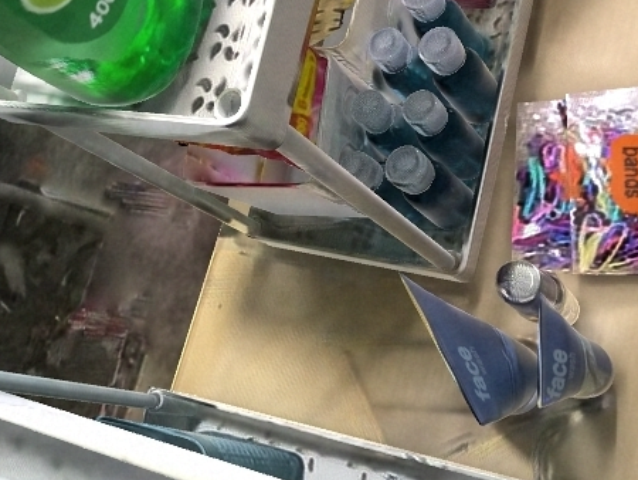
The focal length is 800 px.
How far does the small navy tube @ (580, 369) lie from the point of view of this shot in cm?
The small navy tube @ (580, 369) is at a depth of 41.6 cm.
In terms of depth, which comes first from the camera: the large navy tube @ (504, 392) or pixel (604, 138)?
Checking the large navy tube @ (504, 392) against pixel (604, 138), the one with less depth is the large navy tube @ (504, 392).
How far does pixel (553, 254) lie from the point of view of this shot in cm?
Measured from the camera, pixel (553, 254) is 49.9 cm away.
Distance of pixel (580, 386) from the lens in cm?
The camera's distance to pixel (580, 386) comes out to 42.2 cm.
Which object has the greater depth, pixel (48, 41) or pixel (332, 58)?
Of the two, pixel (48, 41) and pixel (332, 58), the farther is pixel (332, 58).
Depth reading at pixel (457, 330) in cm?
Pixel (457, 330) appears at a camera distance of 40.2 cm.
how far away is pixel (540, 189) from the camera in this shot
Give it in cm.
The distance from the camera to pixel (540, 189) is 50.7 cm.
